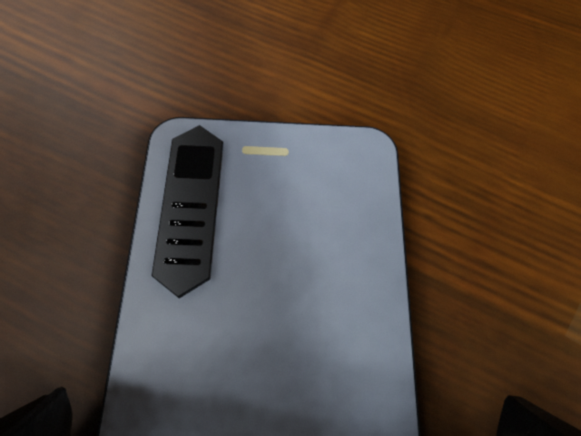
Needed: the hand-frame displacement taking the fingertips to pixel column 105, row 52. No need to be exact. About 2 inches left, 3 inches up and 3 inches forward.
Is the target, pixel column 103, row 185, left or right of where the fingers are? Should be left.
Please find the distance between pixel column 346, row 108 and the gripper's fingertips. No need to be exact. 4 inches in a straight line.
